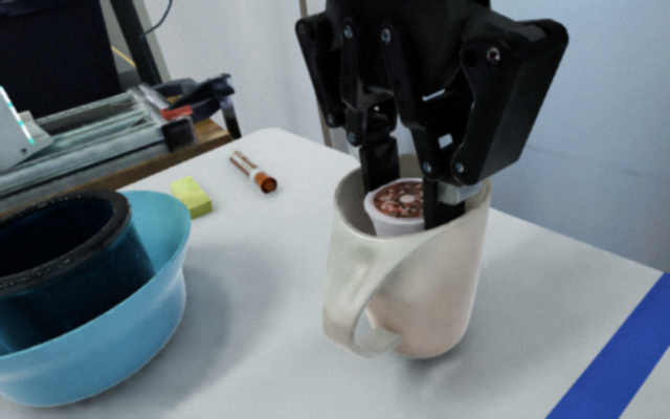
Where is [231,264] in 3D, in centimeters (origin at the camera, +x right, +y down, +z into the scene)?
(-8.7, 4.6, 37.6)

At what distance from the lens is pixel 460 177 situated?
17.8 centimetres

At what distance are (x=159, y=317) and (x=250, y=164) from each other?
9.45 inches

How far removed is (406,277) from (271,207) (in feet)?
0.824

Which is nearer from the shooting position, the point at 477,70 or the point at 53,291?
the point at 477,70

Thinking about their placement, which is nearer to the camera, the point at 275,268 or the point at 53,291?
the point at 53,291

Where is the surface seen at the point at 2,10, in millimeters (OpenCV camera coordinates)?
(-491, -293, 659)

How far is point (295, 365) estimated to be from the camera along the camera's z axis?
0.277 meters

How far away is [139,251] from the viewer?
291 mm

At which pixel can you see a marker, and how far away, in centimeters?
(247, 163), 50.2 centimeters

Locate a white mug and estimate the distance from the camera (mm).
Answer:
[429, 278], 217 mm

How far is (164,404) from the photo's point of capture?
26.7 cm

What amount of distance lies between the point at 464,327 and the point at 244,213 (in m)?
0.257

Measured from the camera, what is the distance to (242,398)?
263 millimetres

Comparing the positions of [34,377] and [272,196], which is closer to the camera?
[34,377]

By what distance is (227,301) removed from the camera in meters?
0.337

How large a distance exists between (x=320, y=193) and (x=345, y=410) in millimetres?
245

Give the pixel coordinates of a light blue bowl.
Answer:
[43,381]

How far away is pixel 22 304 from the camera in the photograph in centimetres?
24.0

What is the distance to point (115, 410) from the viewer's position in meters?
0.270
